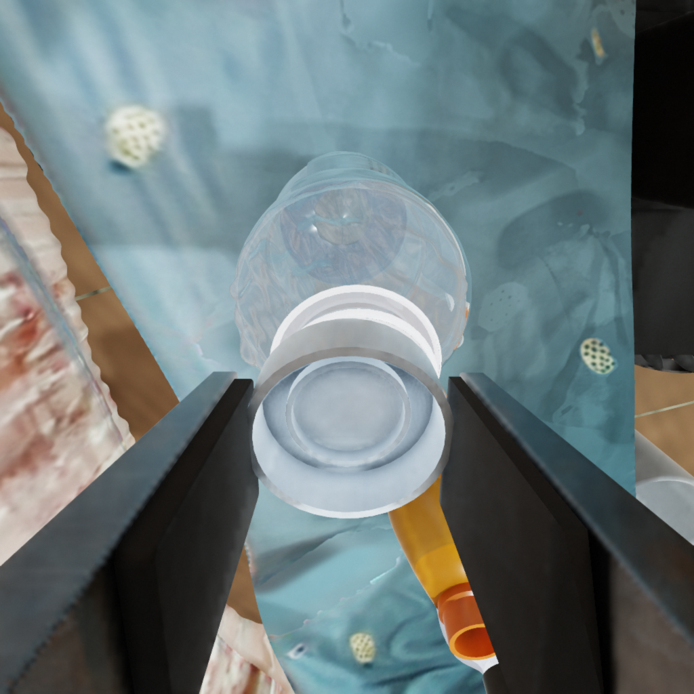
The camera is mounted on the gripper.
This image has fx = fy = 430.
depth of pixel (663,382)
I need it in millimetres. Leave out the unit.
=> 901
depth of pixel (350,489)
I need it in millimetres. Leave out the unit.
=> 81
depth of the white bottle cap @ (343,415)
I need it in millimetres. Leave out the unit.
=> 79
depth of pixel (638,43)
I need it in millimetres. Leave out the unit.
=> 378
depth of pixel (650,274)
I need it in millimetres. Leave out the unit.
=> 517
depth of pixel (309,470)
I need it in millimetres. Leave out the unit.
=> 83
